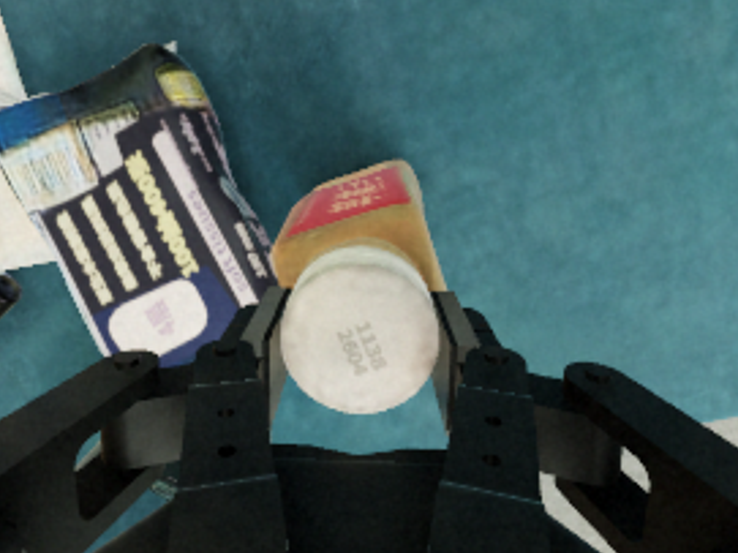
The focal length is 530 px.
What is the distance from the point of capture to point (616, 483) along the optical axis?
11.2 cm

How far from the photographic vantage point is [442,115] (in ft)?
0.901

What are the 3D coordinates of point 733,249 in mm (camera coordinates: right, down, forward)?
(199, -21, 303)

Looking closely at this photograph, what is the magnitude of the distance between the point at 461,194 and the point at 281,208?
99 mm

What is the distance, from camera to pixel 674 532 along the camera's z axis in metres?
0.090

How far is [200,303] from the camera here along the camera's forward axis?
10.01 inches

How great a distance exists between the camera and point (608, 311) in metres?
0.313

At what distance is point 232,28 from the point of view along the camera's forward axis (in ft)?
0.841

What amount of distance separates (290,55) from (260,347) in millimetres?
195

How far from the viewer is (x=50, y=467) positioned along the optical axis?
8.6 centimetres

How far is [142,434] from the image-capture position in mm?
107

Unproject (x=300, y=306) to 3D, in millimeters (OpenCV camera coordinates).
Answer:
(-18, 5, 133)

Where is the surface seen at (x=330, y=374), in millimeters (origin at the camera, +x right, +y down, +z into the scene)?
(-11, 22, 139)

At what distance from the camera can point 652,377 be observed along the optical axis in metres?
0.327
